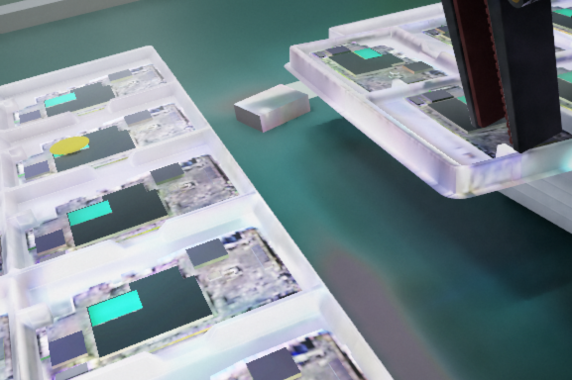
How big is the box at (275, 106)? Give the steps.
Physical size ≈ 5.5 cm
Edges: (240, 121), (305, 94)
Apparent size = √((305 − 240)² + (121 − 94)²) = 70 px
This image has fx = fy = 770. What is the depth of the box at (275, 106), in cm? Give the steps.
Distance from the camera = focal length × physical size / apparent size = 770 × 5.5 / 70 = 60.5 cm
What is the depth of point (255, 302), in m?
0.29
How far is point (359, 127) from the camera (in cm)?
43.0
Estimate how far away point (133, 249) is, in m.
0.33
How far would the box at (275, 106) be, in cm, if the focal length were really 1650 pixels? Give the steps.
Distance from the camera = focal length × physical size / apparent size = 1650 × 5.5 / 70 = 129.6 cm
